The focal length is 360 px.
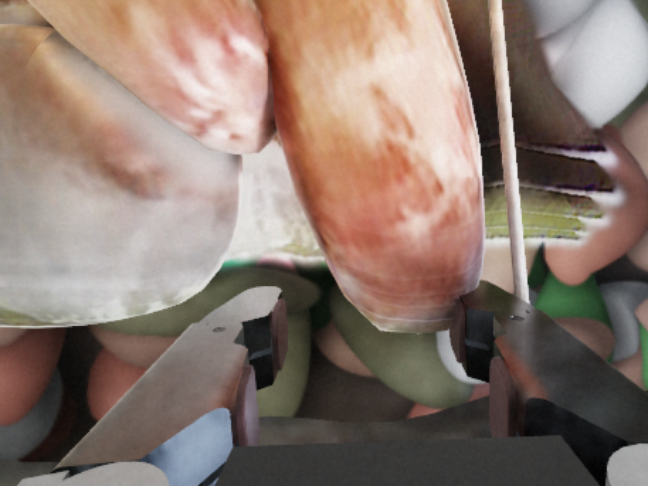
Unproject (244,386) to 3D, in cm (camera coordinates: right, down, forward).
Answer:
(-2.2, 4.2, 11.1)

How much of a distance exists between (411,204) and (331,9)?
95 mm

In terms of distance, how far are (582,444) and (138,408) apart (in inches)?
4.32

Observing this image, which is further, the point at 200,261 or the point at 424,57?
the point at 200,261

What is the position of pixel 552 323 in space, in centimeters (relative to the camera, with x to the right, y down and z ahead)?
(8.8, 3.0, 12.6)

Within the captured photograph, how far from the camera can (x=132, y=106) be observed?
19.5 cm

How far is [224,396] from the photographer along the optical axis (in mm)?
103

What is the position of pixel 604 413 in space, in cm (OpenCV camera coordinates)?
(6.7, 4.0, 7.8)

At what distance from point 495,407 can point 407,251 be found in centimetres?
7.2

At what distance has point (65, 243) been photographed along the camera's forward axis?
0.618 ft

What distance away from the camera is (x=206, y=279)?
22.1 cm

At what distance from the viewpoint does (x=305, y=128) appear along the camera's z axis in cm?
16.8

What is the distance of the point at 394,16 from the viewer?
0.15 meters

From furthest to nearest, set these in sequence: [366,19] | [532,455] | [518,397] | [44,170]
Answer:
[44,170], [366,19], [518,397], [532,455]

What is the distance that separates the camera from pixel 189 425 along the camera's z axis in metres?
0.09

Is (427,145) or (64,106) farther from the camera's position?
(64,106)

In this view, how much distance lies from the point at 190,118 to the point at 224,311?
9.4cm

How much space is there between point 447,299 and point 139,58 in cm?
17.8

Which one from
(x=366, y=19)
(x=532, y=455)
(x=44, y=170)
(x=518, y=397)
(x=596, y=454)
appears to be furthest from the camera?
(x=44, y=170)

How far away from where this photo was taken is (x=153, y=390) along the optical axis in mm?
108

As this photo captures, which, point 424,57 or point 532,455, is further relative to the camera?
point 424,57

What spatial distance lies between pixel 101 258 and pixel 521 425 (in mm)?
195

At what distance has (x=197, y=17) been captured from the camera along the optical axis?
0.16m
